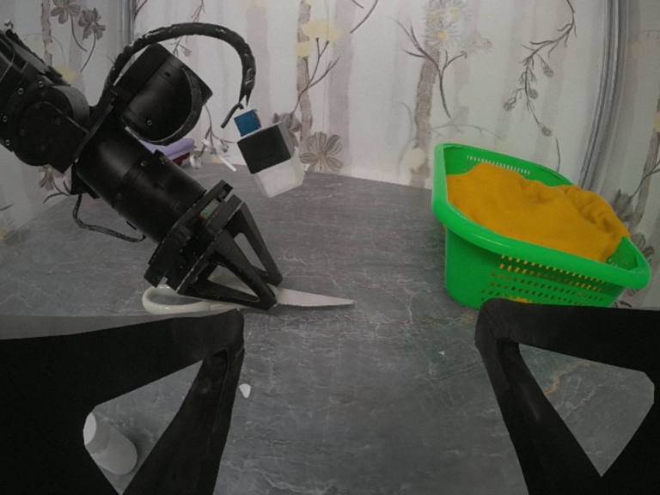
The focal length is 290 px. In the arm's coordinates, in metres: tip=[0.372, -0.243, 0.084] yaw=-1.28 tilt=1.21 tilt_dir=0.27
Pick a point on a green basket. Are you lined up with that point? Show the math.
Green basket: pixel (465, 246)
Where the gripper would land if lowered vertically: (338, 461)
Gap right in the image ~ 0.109 m
Gap up in the image ~ 0.143 m
Image right, in the arm's axes = (cos(yaw), sin(yaw)) = (cos(-1.28), sin(-1.28)) = (0.287, -0.958)
Image up, in the arm's axes = (-sin(yaw), cos(yaw)) = (0.958, 0.287)
Move = gap right * image right + gap up * image up = 0.109 * (0.287, -0.958) + 0.143 * (0.958, 0.287) = (0.168, -0.063) m
New position = tip + move = (0.372, -0.243) + (0.168, -0.063) = (0.540, -0.306) m
Distance to move = sqrt(0.168**2 + (-0.063)**2) = 0.179 m
Lined up (within 0.02 m)? 0.179 >= 0.02, so no
